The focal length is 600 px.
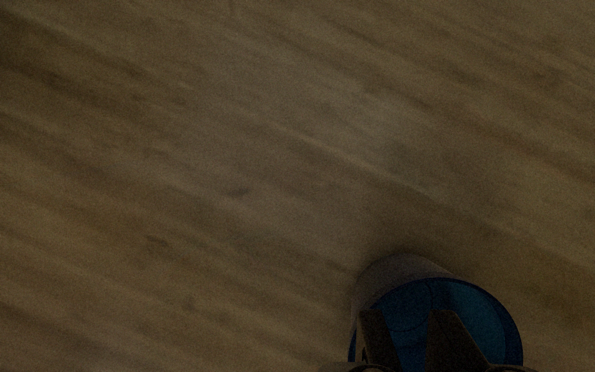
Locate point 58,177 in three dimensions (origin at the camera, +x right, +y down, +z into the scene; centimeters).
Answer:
(-13.2, -0.5, 33.0)

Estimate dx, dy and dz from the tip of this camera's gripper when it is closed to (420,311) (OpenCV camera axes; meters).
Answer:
(0.041, 0.028, 0.172)

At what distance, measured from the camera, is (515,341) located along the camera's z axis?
25.9cm

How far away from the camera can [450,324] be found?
0.15 metres

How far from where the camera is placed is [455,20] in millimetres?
321

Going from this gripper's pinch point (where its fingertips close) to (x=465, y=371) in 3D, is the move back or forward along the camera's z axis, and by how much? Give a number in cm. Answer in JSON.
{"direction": "back", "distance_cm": 3.6}

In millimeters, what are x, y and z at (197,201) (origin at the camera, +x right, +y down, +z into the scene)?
(-55, 9, 332)

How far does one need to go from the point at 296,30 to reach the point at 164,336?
18.8 cm

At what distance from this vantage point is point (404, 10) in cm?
32.0

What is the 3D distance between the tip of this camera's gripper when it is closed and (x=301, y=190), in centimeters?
17.3

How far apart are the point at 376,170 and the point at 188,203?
0.347ft

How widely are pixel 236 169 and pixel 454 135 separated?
12.1 cm

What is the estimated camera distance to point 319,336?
1.127 ft

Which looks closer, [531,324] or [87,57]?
[87,57]

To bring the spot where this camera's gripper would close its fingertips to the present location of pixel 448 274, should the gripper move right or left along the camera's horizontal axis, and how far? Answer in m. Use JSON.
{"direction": "right", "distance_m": 0.038}

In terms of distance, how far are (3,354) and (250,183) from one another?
17.4cm

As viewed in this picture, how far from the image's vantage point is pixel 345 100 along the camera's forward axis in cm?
32.6

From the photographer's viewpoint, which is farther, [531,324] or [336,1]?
[531,324]

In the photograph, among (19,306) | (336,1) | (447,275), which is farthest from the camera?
(19,306)

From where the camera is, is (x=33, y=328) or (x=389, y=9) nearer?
(x=389, y=9)

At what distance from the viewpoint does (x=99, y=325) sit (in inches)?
13.44

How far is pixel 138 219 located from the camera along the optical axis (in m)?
0.33

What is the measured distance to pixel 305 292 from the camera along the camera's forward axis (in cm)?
34.0

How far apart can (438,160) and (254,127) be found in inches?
4.08

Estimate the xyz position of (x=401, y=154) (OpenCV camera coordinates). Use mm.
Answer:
(58, -17, 330)

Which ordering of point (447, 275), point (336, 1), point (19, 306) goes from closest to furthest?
point (447, 275), point (336, 1), point (19, 306)

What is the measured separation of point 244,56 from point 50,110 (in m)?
0.11
